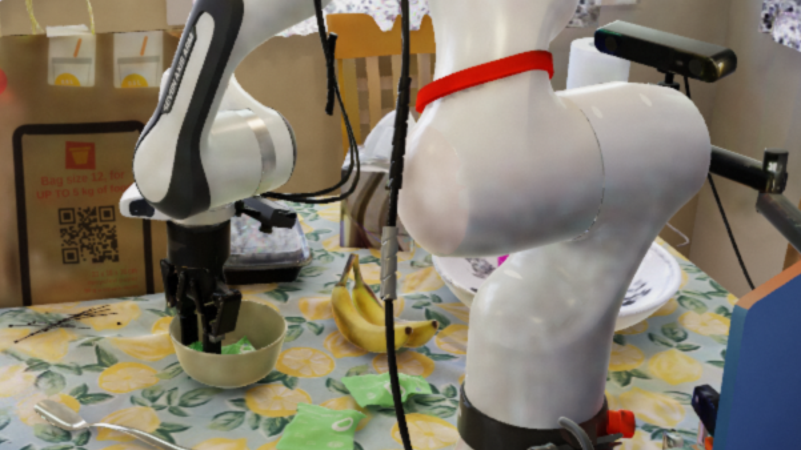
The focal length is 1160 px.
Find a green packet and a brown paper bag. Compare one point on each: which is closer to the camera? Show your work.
Green packet: pixel (328, 429), depth: about 130.8 cm
Brown paper bag: pixel (55, 95), depth: about 152.8 cm
Depths: 130.8 < 152.8
Answer: green packet
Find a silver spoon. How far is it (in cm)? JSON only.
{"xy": [65, 418], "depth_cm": 135.3}
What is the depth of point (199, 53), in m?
1.10
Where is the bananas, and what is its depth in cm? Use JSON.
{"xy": [369, 333], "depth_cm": 148.8}
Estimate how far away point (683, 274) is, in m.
1.73
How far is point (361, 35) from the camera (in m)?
2.41
